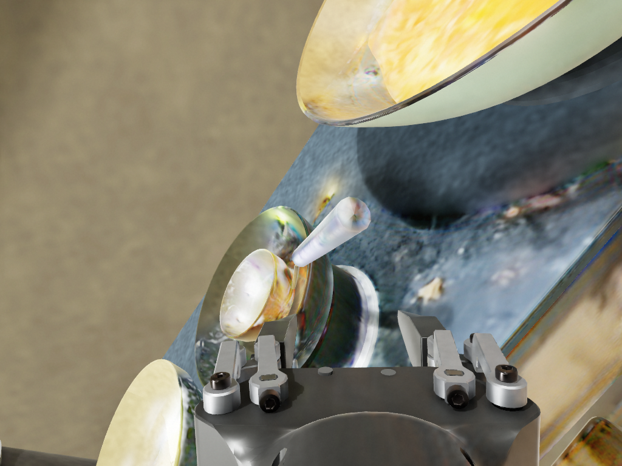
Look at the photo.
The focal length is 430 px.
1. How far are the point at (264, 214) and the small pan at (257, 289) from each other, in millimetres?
100 mm.
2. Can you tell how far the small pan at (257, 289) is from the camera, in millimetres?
552 mm.
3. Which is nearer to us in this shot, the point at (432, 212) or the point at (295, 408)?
The point at (295, 408).
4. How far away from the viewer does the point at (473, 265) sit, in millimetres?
409 mm.
